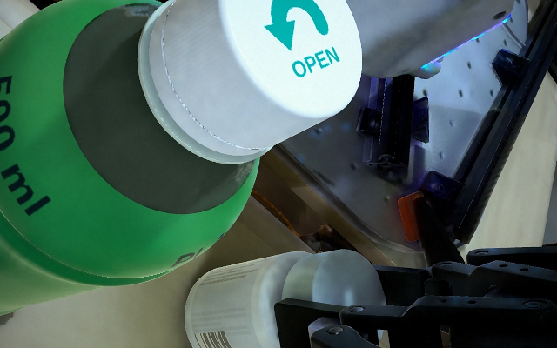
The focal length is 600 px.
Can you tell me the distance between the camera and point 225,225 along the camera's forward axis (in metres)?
0.134

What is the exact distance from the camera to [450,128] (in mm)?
540

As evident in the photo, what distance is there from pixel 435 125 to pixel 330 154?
0.457 feet

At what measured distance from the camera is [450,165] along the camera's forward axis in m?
0.526

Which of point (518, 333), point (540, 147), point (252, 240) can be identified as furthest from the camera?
point (540, 147)

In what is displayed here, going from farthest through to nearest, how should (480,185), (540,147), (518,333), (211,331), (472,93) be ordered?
(540,147) > (472,93) > (480,185) > (211,331) > (518,333)

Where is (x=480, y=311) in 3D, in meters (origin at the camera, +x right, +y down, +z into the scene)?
(0.060, 0.041, 0.178)

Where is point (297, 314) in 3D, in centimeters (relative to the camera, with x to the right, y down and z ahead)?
(0.7, 5.3, 23.0)

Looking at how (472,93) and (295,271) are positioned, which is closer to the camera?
(295,271)

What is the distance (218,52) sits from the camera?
0.087 meters

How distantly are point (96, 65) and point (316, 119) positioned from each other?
0.043m

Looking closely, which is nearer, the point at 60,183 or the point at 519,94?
the point at 60,183

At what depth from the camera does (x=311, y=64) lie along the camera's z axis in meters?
0.094

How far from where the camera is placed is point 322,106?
0.093 meters

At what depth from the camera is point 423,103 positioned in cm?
49.6

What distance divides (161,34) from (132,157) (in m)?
0.024

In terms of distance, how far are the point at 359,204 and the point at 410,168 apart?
0.074 metres

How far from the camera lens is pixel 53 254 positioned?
12.2 cm

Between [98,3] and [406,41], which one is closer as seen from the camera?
[98,3]

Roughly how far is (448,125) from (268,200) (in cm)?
84.3

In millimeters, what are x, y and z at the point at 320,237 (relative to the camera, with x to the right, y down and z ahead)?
(37, 56, 535)

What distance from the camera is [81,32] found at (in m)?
0.114
